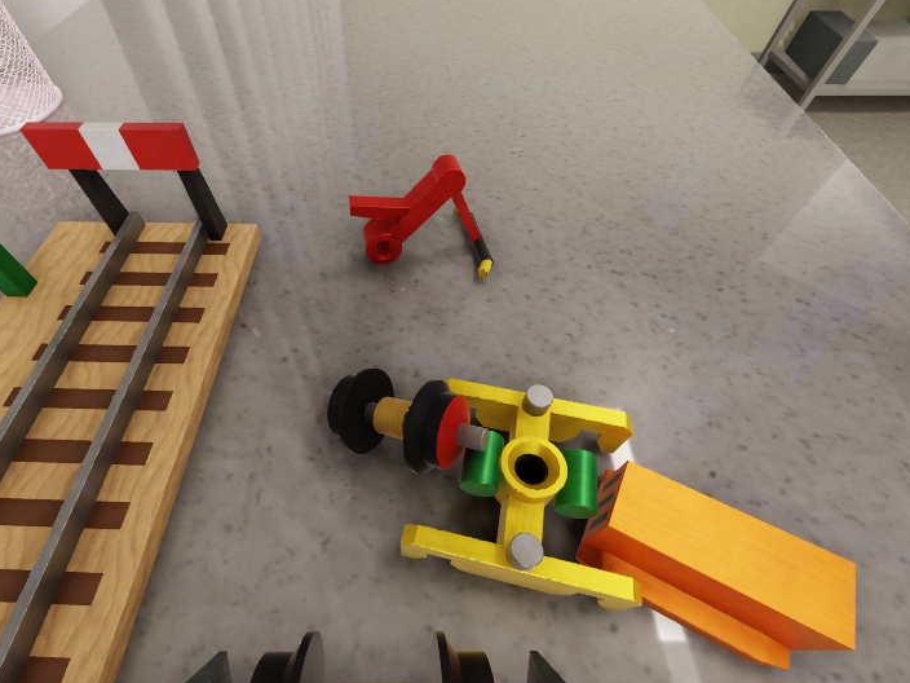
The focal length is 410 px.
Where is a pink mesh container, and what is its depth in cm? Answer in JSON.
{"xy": [25, 96], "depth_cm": 30.9}
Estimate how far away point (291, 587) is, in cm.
13.2
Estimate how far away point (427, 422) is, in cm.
12.2
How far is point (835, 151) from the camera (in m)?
0.259
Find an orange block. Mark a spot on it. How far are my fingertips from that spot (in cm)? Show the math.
Where the fingertips would meet: pixel (377, 678), depth ≈ 8.8 cm
Orange block: pixel (668, 551), depth ≈ 11.3 cm
Forward = object depth − fingertip depth = 11.3 − 8.8 = 2.5 cm
Right of the fingertips ≈ 7.8 cm
Down from the fingertips ≈ -1.7 cm
Distance = √(forward² + right² + down²) = √(2.5² + 7.8² + (-1.7)²) = 8.4 cm
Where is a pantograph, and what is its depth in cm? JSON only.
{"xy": [431, 194], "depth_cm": 18.2}
